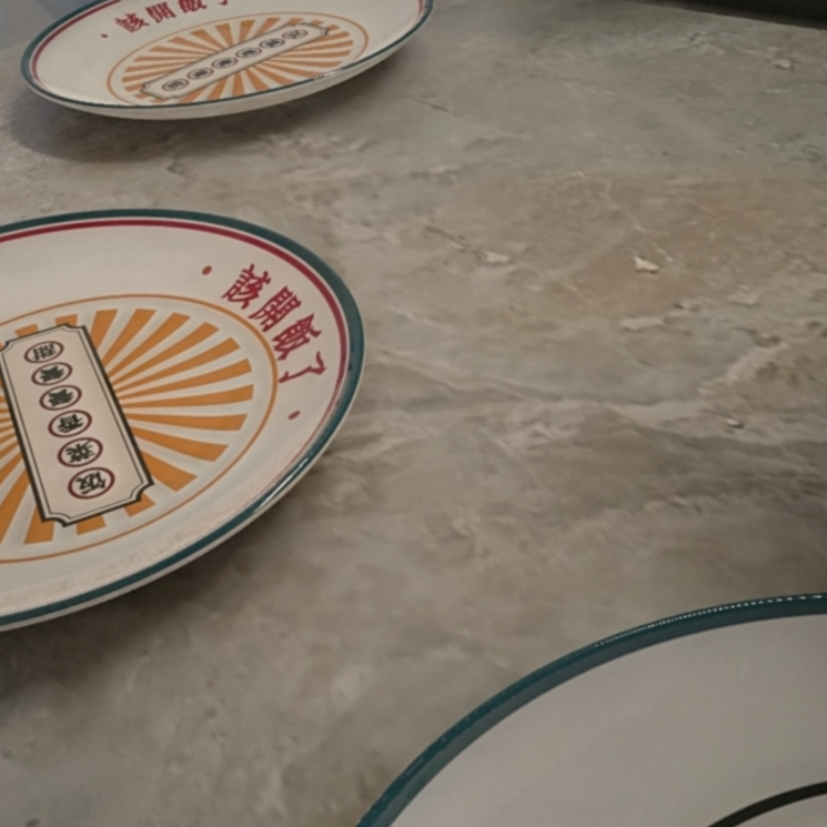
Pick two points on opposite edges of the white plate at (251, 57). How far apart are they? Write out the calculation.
Actual size ≈ 17.6 cm
Edges: (22, 76), (433, 1)
Size in pixels = sqrt((433 - 22)^2 + (76 - 1)^2) = 418 px
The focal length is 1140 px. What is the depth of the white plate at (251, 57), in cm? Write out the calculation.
Depth = focal length * actual size / size in pixels = 1140 * 17.6 / 418 = 48.0 cm
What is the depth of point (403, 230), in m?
0.365
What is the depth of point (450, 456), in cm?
27.3
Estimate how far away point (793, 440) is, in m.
0.260
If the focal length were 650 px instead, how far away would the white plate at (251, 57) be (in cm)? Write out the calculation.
Depth = focal length * actual size / size in pixels = 650 * 17.6 / 418 = 27.4 cm
